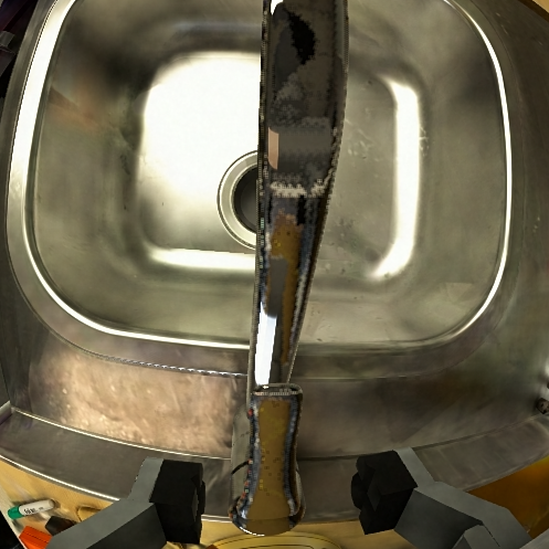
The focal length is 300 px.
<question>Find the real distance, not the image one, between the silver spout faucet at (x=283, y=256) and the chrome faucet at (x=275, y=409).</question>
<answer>5.4 centimetres</answer>
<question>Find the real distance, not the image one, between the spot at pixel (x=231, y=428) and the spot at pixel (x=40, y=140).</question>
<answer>28.4 centimetres</answer>
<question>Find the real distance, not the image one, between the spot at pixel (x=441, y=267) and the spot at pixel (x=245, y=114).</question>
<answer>28.8 centimetres</answer>
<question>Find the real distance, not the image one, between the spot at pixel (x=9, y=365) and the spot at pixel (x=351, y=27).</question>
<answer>52.4 centimetres</answer>
